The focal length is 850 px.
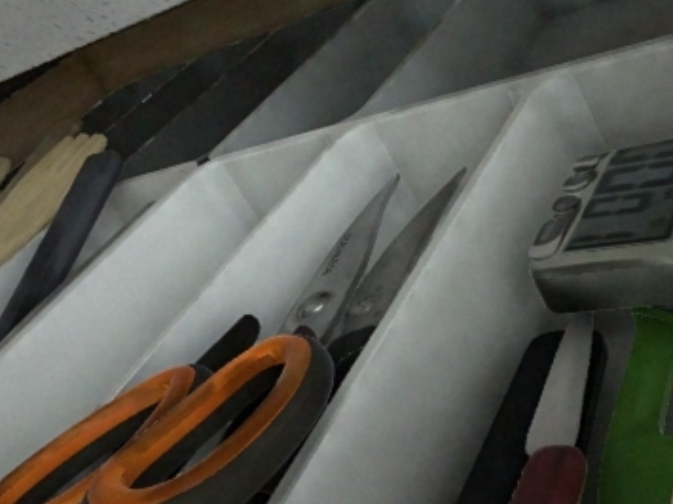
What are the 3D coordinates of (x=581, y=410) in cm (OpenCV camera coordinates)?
(6.1, 4.0, 21.0)

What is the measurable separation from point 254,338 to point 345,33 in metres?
0.29

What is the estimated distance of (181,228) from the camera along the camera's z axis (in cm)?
40.3

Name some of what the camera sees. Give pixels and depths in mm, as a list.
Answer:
- tray (571, 6): 499 mm

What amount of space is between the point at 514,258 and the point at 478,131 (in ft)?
0.27

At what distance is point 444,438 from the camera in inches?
8.74

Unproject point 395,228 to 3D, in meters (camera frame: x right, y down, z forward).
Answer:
(0.026, -0.010, 0.366)

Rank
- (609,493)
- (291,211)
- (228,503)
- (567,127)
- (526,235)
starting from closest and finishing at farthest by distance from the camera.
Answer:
(228,503) < (609,493) < (526,235) < (567,127) < (291,211)

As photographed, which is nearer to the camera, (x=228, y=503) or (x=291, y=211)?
(x=228, y=503)

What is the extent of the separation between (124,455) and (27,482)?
0.158 ft

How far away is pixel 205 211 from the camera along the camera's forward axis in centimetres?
41.5

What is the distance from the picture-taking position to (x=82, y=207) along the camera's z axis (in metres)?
0.45

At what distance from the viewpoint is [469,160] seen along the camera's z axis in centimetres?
33.9

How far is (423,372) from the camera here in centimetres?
22.1

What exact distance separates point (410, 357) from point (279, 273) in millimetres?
107

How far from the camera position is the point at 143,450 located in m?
0.20

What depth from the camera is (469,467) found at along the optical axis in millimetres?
226
